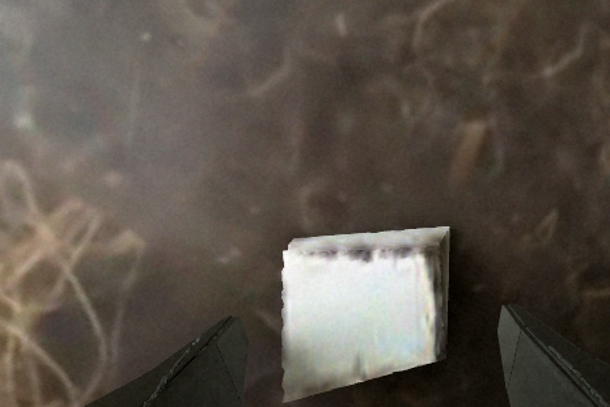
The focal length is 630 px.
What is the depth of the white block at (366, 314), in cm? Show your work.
Actual size ≈ 3.7 cm
Opposite edges: (281, 314), (447, 314)
Apparent size = 447 - 281 = 166 px
Depth = focal length · actual size / apparent size = 630 · 3.7 / 166 = 14.0 cm
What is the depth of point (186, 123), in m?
0.148
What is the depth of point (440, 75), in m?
0.151
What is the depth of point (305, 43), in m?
0.147
